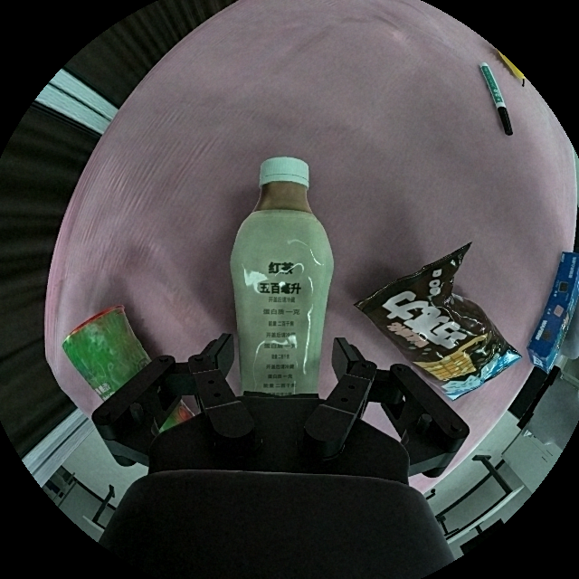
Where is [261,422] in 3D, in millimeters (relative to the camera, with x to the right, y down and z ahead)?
(-10, 45, 64)

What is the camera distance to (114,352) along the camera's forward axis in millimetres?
124

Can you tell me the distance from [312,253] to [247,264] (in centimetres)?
3.2

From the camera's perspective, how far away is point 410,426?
0.213 feet

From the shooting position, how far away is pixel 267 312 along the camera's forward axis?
111 millimetres

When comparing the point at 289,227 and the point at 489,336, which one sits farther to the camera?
the point at 489,336

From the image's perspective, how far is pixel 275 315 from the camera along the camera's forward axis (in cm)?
11.2

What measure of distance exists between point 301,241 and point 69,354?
0.192 m

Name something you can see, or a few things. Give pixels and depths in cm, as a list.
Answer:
- blue cookie box (530, 347): 18.2 cm
- milk tea bottle (271, 360): 11.7 cm

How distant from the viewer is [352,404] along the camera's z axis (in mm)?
66

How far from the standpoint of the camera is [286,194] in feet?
0.375

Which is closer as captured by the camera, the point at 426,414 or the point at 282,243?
the point at 426,414

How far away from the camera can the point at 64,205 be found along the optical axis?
16.1 centimetres

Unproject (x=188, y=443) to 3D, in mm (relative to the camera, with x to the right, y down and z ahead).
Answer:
(-31, 47, 50)

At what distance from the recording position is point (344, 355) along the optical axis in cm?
11.9

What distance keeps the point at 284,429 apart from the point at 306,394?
0.075 feet

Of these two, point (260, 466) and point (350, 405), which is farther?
point (350, 405)

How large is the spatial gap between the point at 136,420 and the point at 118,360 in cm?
10.0
